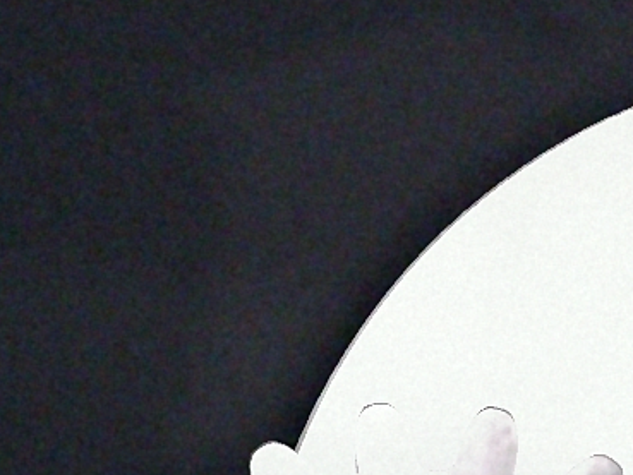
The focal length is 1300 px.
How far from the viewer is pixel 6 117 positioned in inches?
5.82

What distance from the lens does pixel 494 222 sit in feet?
0.424

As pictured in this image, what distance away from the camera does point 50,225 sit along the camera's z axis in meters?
0.141

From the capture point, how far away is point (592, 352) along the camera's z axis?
122 millimetres

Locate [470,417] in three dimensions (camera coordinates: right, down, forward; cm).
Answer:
(1.4, 1.7, 11.9)

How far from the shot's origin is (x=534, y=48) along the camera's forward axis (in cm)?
15.0

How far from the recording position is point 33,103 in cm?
14.9

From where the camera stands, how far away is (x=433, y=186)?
141 millimetres

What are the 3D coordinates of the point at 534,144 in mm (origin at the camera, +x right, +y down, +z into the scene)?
(24, -10, 143)

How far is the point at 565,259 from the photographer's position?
0.417 feet

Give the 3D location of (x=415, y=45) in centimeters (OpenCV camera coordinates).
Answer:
(1.1, -2.2, 15.1)

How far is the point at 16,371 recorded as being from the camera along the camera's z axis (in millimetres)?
132
